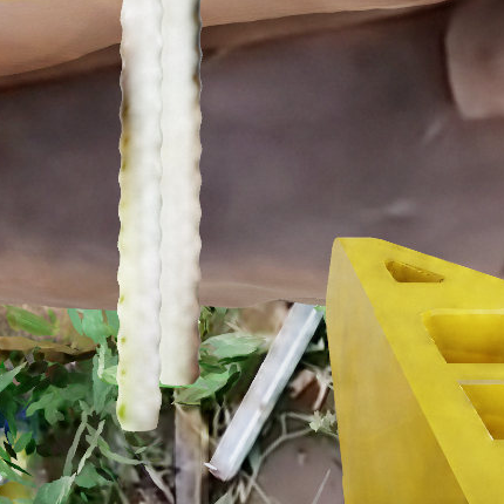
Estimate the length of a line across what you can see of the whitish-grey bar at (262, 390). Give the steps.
Physical size ≈ 4.5 cm
Edges: (250, 384), (277, 399)
Size in pixels = √((277 - 250)² + (399 - 384)²) = 31 px
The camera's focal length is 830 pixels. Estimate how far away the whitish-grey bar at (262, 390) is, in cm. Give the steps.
Depth = focal length × physical size / size in pixels = 830 × 4.5 / 31 = 120.5 cm
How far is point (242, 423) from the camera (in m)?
1.22
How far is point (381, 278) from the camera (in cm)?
8.5
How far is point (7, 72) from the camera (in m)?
0.28
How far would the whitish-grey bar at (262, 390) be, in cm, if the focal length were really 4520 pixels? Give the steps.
Depth = focal length × physical size / size in pixels = 4520 × 4.5 / 31 = 656.1 cm
